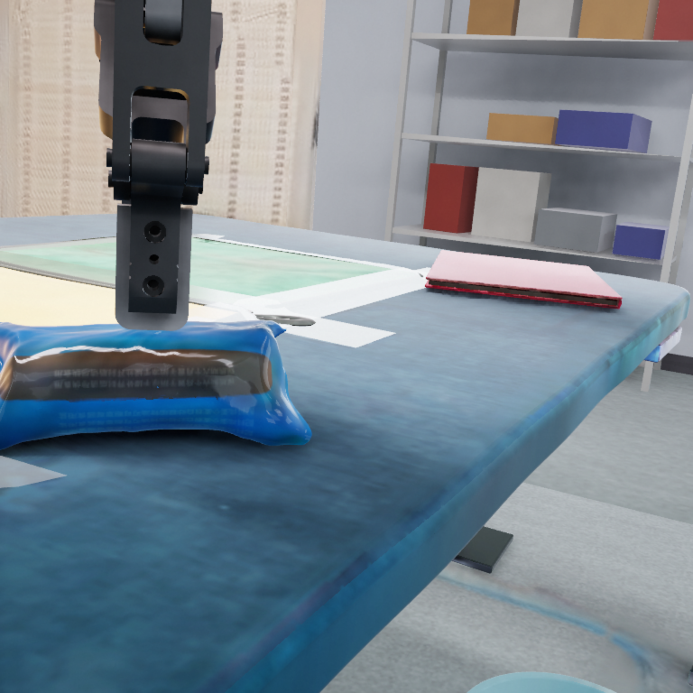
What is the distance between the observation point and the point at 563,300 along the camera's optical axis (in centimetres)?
66.9

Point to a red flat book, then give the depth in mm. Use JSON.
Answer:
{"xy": [488, 269], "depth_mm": 768}

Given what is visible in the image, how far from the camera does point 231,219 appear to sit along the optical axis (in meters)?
1.164

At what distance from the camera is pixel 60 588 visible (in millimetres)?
197

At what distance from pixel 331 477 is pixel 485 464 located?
0.209ft

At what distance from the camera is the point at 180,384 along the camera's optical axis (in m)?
0.284

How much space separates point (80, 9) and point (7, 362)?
1.070m

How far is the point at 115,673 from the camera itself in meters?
0.168

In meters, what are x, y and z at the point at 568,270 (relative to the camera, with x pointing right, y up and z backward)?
(0.221, 0.076, -0.820)

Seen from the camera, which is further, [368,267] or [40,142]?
[40,142]

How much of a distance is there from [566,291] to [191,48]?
0.503m

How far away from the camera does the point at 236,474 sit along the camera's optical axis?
27.5 centimetres

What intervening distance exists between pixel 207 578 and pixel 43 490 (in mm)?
72

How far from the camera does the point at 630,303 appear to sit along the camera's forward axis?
0.718 m

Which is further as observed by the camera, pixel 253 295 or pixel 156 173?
pixel 253 295

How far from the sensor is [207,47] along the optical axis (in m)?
0.215

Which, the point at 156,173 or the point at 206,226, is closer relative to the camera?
the point at 156,173

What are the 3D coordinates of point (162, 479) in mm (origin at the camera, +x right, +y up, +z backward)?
(-59, -43, -265)
